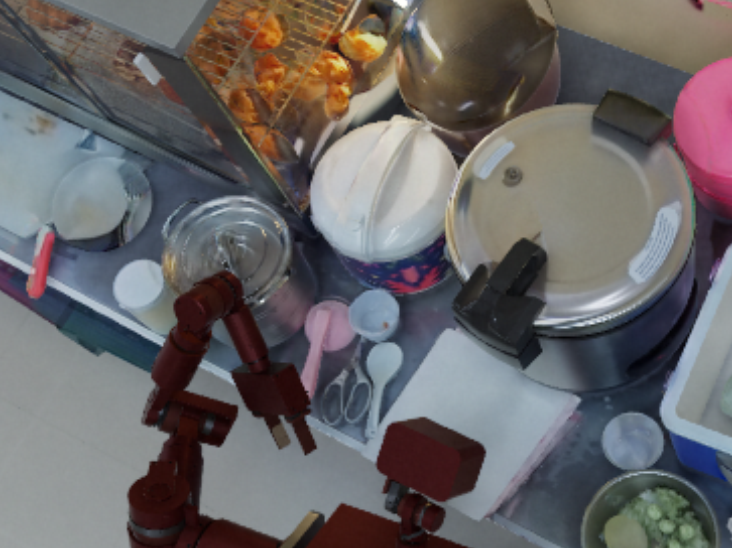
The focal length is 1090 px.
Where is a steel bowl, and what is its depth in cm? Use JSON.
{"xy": [589, 538], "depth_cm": 173.4}
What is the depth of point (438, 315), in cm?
198.5
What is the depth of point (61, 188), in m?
2.152
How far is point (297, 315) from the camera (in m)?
1.964
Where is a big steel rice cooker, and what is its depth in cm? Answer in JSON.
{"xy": [533, 210], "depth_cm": 164.0}
